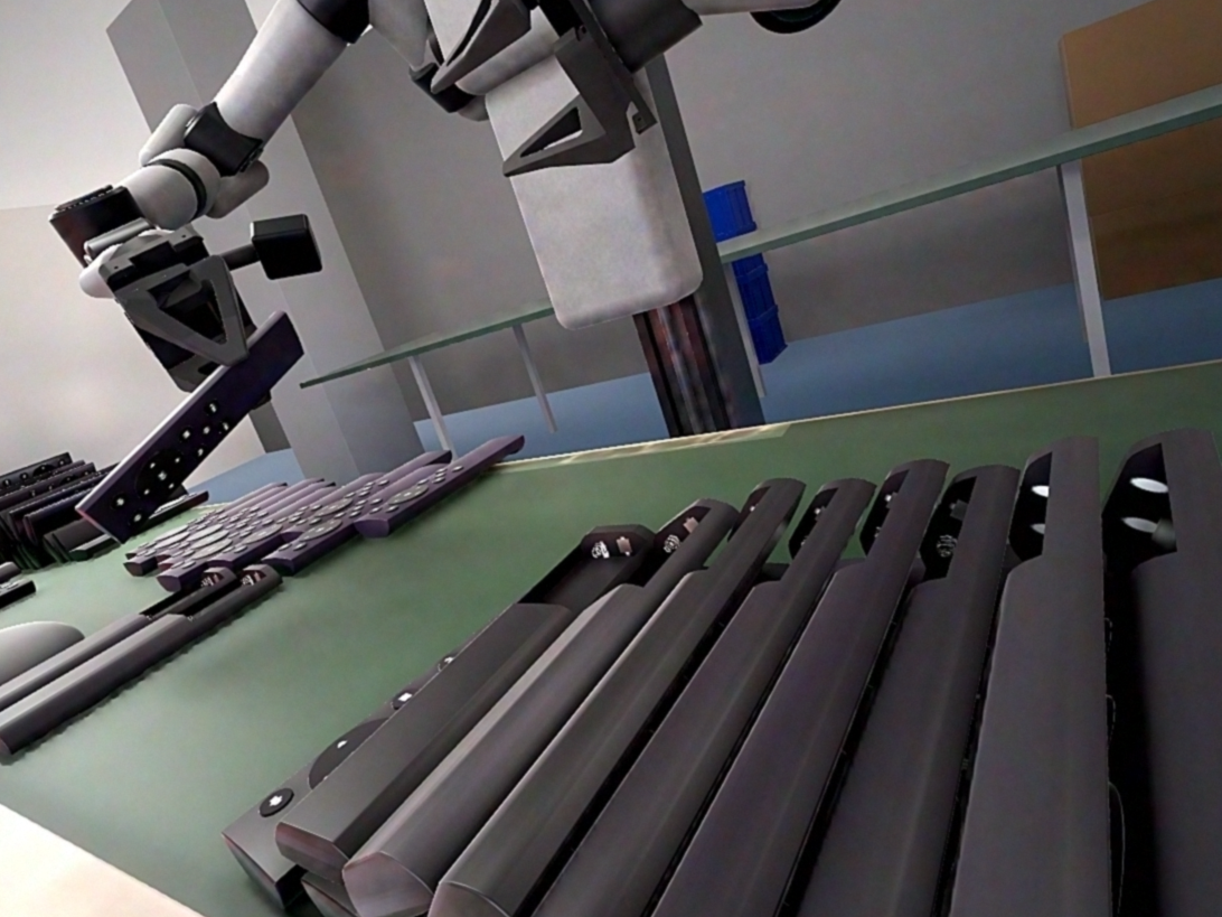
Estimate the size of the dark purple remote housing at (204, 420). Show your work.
True size ≈ 16.8 cm
Endpoints: (97, 528), (295, 330)
Size in the image = √((295 - 97)² + (528 - 330)²) = 280 px
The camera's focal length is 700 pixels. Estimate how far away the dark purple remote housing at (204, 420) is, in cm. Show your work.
Distance = focal length · true size / size in the image = 700 · 16.8 / 280 = 42.0 cm
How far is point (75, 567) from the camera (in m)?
0.82
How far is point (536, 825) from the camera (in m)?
0.13
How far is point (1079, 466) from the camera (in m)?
0.17
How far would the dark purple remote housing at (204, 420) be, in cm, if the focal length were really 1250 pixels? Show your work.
Distance = focal length · true size / size in the image = 1250 · 16.8 / 280 = 75.0 cm
